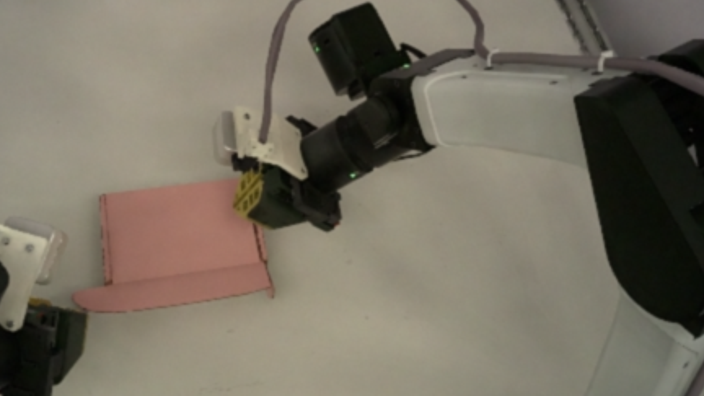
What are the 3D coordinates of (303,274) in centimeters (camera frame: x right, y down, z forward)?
(-4.9, 7.8, 82.7)

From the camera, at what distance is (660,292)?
16.65 inches

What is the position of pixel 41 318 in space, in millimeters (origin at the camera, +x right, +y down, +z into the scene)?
(-227, 88, 589)

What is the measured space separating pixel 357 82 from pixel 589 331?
36.5 centimetres

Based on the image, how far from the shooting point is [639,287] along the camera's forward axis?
436 mm

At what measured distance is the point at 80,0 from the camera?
992 millimetres

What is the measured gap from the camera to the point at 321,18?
3.371ft

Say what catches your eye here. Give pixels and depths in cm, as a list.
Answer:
- pink cardboard box [176, 227]: 79.0 cm

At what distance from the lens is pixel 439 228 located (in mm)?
878

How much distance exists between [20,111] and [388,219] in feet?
1.400

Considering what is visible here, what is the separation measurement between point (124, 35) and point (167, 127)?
0.153 meters

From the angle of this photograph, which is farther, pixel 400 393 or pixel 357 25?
pixel 400 393

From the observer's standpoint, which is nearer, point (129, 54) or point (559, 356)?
point (559, 356)

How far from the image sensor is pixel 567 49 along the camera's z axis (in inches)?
41.45

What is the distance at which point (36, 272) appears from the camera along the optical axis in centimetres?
57.1

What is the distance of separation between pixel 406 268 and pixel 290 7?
0.330m

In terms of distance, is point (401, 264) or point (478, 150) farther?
point (478, 150)

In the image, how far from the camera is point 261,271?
770 mm
